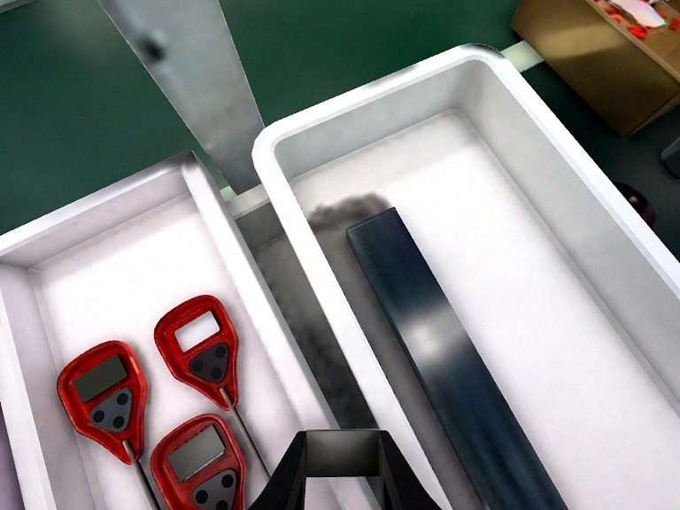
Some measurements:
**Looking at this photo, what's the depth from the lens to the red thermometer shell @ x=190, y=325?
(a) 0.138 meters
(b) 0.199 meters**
b

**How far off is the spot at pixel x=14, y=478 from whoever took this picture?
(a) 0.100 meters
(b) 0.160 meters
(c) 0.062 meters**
b

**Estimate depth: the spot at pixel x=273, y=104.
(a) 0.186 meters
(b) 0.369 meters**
b

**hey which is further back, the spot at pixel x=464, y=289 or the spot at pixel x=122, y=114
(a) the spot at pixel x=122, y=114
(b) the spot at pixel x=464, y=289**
a

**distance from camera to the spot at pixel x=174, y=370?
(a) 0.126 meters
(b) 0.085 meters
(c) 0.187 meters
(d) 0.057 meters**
c

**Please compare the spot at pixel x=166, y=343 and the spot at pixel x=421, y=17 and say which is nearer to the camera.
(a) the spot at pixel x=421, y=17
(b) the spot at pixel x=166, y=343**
b

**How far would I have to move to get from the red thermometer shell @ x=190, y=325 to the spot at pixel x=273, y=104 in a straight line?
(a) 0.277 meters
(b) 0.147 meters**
a

